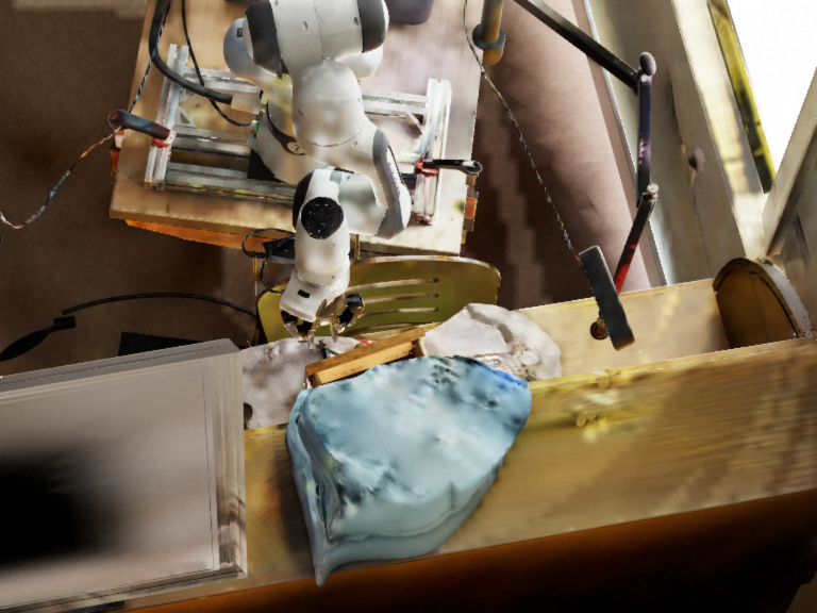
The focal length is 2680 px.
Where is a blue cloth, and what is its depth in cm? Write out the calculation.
Pixel: (445, 423)
Endpoints: (297, 493), (527, 418)
Size in the image = sqrt((527 - 297)^2 + (493 - 418)^2) = 242 px
True size ≈ 35.7 cm
Depth = focal length * true size / size in the image = 2680 * 35.7 / 242 = 395.4 cm
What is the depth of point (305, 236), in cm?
420.1
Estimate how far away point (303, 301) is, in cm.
428.8
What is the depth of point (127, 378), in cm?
311.8
